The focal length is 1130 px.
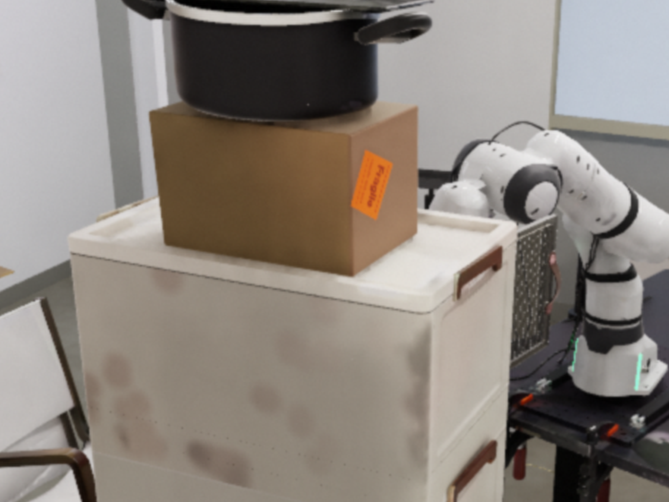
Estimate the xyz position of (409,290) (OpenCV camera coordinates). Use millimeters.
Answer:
(79, 42, 1205)

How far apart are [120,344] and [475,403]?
1.426ft

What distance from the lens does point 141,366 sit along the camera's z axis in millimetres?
1398

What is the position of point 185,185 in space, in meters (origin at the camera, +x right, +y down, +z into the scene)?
(-0.169, -0.074, 1.344)

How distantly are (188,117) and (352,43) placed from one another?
0.671 feet

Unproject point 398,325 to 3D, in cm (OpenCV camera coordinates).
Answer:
(6.9, 8.0, 121.2)

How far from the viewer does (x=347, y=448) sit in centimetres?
129.1

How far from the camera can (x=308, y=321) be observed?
1.26m

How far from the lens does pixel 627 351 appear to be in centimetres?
218.2

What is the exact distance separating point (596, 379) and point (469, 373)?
36.67 inches

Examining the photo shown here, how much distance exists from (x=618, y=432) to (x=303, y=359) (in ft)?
3.41

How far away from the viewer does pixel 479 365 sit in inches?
54.36

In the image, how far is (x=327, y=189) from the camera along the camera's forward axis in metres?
1.25

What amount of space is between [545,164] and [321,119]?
0.71 metres

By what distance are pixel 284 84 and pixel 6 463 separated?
62.40 inches

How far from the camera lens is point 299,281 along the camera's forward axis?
125.4 centimetres

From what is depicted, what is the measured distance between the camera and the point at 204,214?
134.3 cm

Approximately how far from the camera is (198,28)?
1245 mm
